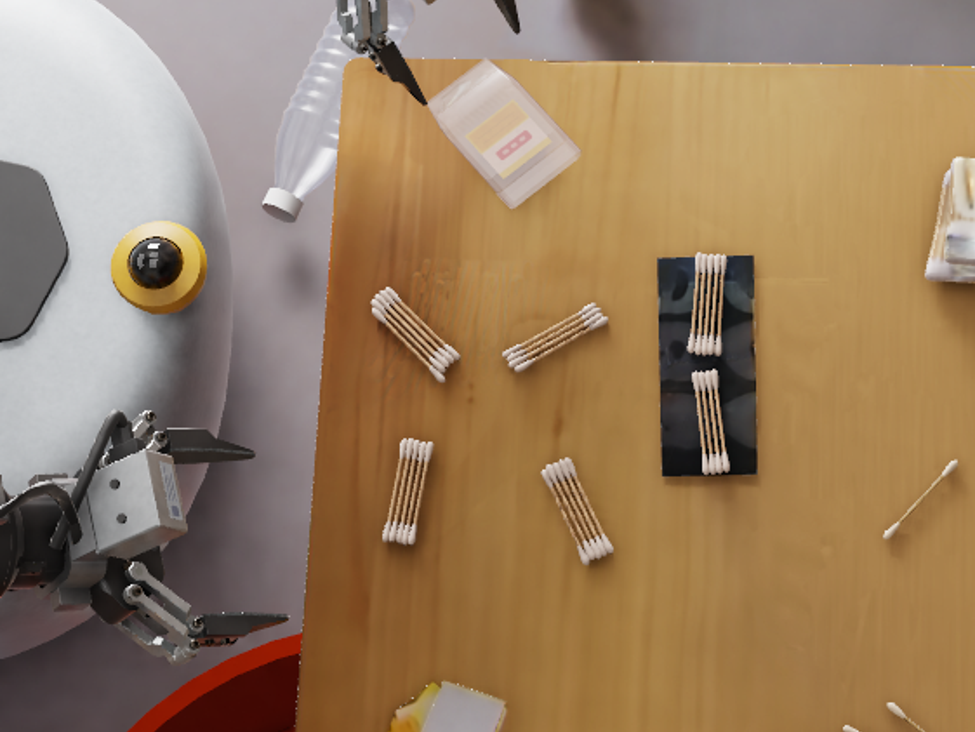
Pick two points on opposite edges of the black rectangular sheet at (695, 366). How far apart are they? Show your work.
True size ≈ 6.2 cm
Opposite edges: (658, 367), (755, 365)
Apparent size = √((755 - 658)² + (367 - 365)²) = 97 px
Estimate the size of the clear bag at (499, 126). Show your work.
True size ≈ 9.4 cm
Opposite edges: (457, 79), (548, 182)
Apparent size = √((548 - 457)² + (182 - 79)²) = 137 px
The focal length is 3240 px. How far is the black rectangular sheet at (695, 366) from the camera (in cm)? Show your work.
Distance = focal length · true size / apparent size = 3240 · 6.2 / 97 = 207.1 cm
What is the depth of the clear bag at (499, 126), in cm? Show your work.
Distance = focal length · true size / apparent size = 3240 · 9.4 / 137 = 222.3 cm
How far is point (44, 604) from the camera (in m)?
2.411
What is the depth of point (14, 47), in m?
2.456
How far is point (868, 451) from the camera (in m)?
2.054
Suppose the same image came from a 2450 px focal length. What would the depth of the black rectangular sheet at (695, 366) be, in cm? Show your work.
Distance = focal length · true size / apparent size = 2450 · 6.2 / 97 = 156.6 cm
